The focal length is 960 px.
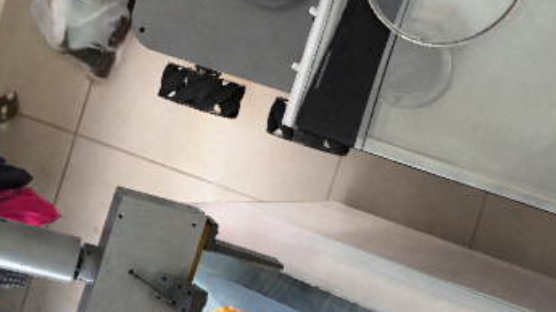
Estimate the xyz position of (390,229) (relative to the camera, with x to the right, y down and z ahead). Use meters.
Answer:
(0.217, 0.140, 1.857)

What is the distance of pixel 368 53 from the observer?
116.8cm

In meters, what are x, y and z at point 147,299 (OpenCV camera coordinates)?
(-0.121, 0.133, 0.896)

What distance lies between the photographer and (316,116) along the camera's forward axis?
3.900 ft

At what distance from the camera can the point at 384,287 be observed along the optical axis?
113.1cm

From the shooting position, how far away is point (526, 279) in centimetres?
174.1

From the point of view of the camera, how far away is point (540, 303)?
1462 millimetres

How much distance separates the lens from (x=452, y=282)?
4.515ft

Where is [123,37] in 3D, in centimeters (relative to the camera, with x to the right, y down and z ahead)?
(-36.5, -27.9, 224.1)

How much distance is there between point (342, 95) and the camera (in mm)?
1178

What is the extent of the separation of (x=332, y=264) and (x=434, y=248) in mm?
624

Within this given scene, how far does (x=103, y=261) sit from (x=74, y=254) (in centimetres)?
2.7

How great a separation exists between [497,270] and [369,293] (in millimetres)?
709

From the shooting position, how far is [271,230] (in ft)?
4.265

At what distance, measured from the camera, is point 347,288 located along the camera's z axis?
1.064m
